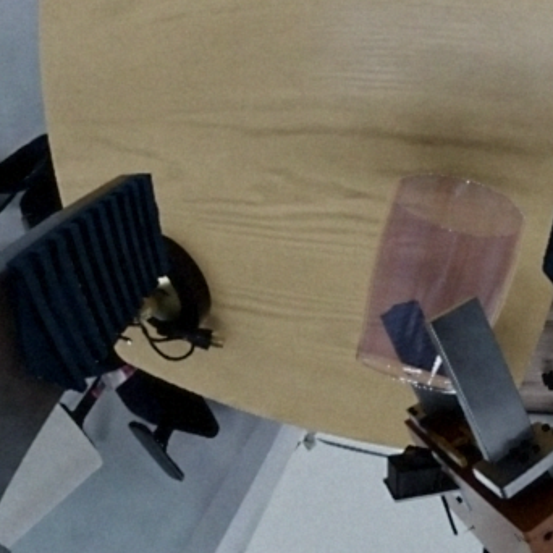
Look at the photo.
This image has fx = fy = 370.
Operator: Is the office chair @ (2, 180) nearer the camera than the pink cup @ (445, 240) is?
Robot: No.
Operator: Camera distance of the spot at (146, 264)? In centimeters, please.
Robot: 7.9 centimeters.
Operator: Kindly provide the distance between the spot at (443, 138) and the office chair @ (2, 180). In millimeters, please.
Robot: 1128 millimeters.
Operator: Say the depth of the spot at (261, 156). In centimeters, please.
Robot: 29.1 centimeters.
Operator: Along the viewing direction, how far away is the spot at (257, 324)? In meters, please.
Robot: 0.400 meters.
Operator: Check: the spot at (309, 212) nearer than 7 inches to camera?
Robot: No.
